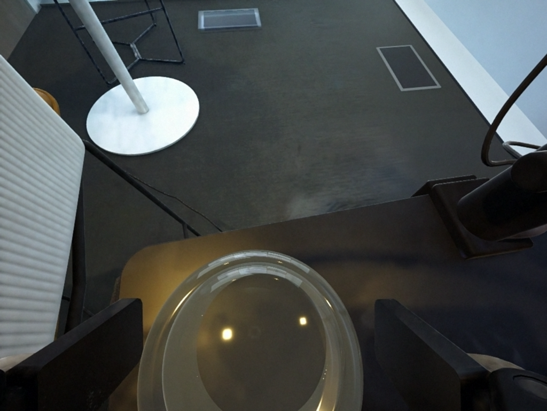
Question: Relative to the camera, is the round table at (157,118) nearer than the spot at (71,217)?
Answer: no

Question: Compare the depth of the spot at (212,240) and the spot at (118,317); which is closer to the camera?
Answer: spot at (118,317)

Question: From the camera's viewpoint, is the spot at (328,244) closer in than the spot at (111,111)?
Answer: yes

